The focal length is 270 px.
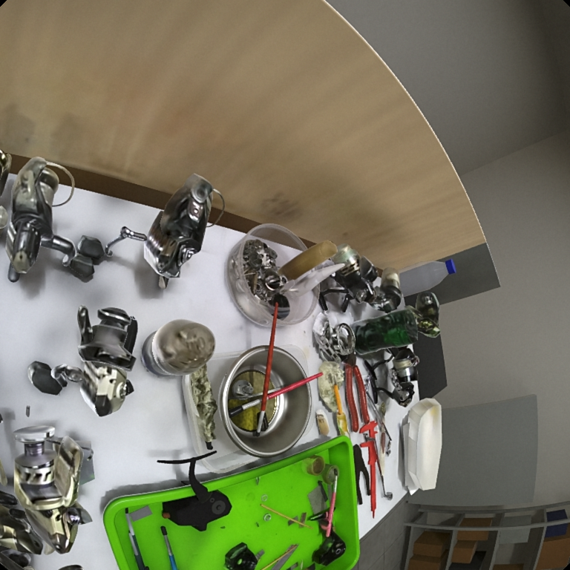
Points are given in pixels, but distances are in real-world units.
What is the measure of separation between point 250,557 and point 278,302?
37.1cm

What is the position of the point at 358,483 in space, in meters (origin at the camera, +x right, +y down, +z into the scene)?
(0.140, 0.380, 0.417)

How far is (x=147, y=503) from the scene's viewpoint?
0.173m

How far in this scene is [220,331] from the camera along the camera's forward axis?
13.46 inches

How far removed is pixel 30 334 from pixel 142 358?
0.125 m

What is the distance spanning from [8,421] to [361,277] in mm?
515

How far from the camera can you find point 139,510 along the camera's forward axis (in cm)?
18.8

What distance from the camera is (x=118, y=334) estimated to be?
18.5 cm

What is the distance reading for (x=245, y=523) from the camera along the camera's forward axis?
0.259 metres

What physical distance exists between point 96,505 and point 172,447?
116 mm

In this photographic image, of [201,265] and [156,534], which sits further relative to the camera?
[201,265]

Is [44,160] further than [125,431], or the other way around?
[125,431]

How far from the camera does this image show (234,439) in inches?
10.21

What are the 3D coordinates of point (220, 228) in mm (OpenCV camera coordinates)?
(-94, -82, 389)

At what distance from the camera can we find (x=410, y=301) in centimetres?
99.6

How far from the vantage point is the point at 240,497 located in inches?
10.71

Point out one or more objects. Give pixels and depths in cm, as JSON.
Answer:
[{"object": "fishing reel", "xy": [37, 471], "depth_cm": 9.4}, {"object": "grey reel", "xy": [179, 243], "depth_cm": 23.1}]

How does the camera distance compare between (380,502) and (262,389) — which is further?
(380,502)
